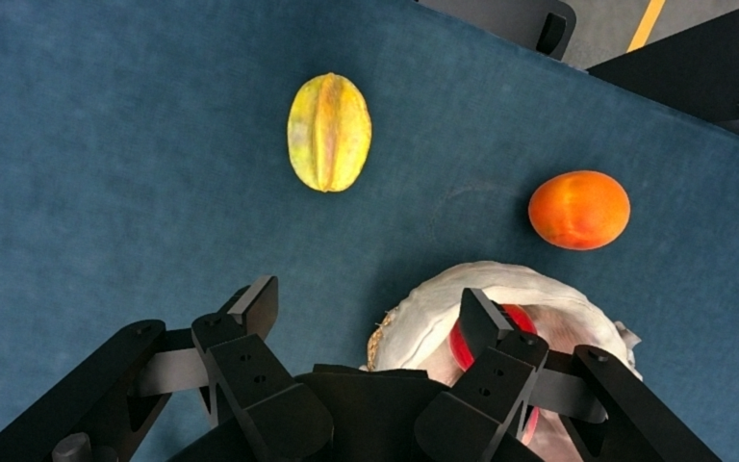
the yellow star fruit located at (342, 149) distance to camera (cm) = 26
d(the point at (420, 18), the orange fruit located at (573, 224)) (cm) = 23
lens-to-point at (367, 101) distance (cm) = 30
